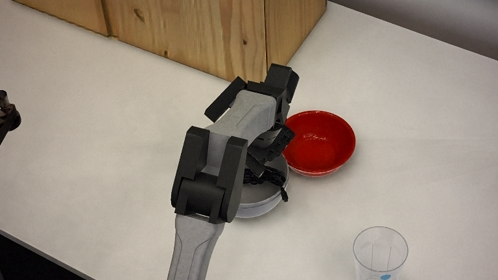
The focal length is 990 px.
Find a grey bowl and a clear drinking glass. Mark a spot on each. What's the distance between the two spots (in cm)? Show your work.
Grey bowl: at (261, 210), depth: about 188.7 cm
Clear drinking glass: at (383, 258), depth: about 178.4 cm
Offset across the image: about 23.2 cm
Depth offset = 188.7 - 178.4 = 10.3 cm
Total distance = sqrt(offset across the image^2 + depth offset^2) = sqrt(23.2^2 + 10.3^2) = 25.4 cm
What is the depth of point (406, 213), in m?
1.928
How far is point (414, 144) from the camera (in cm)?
204.0
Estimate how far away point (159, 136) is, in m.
2.081
